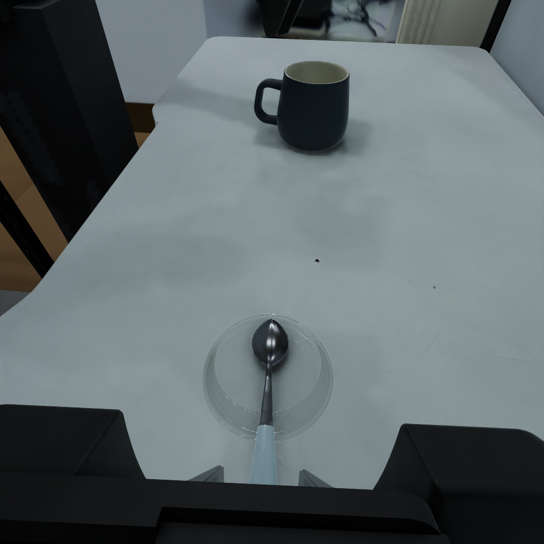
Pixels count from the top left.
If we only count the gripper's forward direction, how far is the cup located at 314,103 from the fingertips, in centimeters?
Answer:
35.2 cm.
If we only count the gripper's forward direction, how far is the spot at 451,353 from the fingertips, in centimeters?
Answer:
12.7 cm.
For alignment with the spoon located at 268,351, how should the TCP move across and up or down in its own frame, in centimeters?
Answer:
0.1 cm left and 1.6 cm down.
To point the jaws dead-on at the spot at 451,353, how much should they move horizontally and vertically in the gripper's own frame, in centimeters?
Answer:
14.0 cm right and 2.1 cm down.
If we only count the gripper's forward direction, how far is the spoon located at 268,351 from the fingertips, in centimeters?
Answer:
11.9 cm.
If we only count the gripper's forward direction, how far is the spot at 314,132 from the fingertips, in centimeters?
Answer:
36.4 cm.
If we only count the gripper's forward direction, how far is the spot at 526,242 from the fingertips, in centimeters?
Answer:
24.0 cm.
